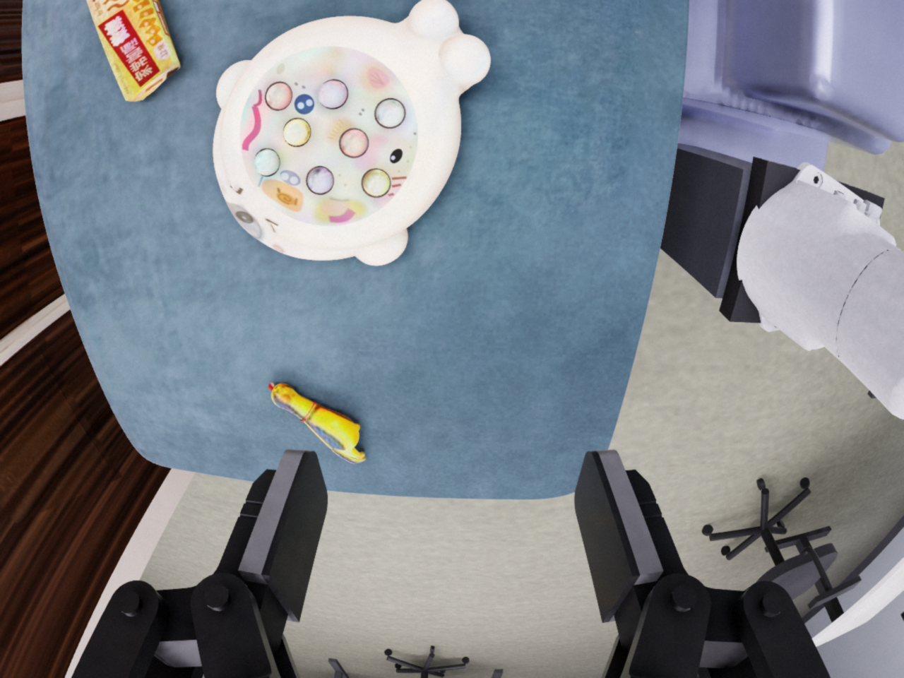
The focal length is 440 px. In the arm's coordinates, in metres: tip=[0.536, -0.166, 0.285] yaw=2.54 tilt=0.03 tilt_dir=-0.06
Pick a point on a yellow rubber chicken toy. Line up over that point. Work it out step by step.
Yellow rubber chicken toy: at (332, 424)
Where the gripper would land: (459, 201)
Error right in the picture ≈ -0.138 m
Error up in the picture ≈ -0.233 m
Picture right, in the arm's axes = (cos(yaw), sin(yaw)) = (cos(2.54), sin(2.54)) = (-0.824, 0.566)
Picture up, in the arm's axes = (-sin(yaw), cos(yaw)) = (-0.566, -0.824)
Move = error right × picture right + error up × picture up = -0.138 × (-0.824, 0.566) + (-0.233) × (-0.566, -0.824) = (0.246, 0.114) m
New position = tip + move = (0.536, -0.166) + (0.246, 0.114) = (0.782, -0.052) m
Distance to move = √(0.246² + 0.114²) = 0.271 m
Lined up to begin with (within 0.02 m)? 0.271 ≥ 0.02, so no
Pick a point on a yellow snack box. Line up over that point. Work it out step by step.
Yellow snack box: at (144, 57)
Where the gripper would land: (459, 201)
Error right in the picture ≈ -0.283 m
Error up in the picture ≈ 0.167 m
Picture right, in the arm's axes = (cos(yaw), sin(yaw)) = (cos(2.54), sin(2.54)) = (-0.824, 0.566)
Picture up, in the arm's axes = (-sin(yaw), cos(yaw)) = (-0.566, -0.824)
Move = error right × picture right + error up × picture up = -0.283 × (-0.824, 0.566) + 0.167 × (-0.566, -0.824) = (0.139, -0.298) m
New position = tip + move = (0.536, -0.166) + (0.139, -0.298) = (0.675, -0.464) m
Distance to move = √(0.139² + (-0.298)²) = 0.329 m
Lined up to begin with (within 0.02 m)? 0.329 ≥ 0.02, so no
